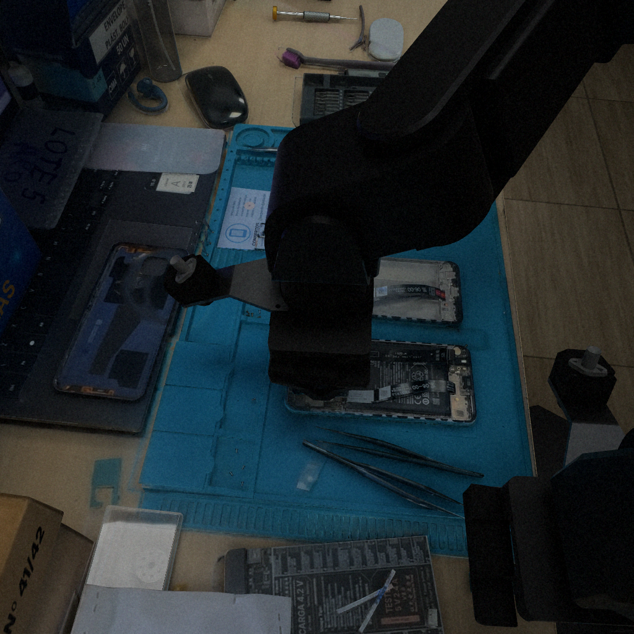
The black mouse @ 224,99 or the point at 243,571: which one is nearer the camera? The point at 243,571
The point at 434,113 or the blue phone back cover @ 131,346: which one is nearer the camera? The point at 434,113
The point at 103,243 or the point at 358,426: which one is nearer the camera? The point at 358,426
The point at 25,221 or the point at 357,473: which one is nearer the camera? The point at 357,473
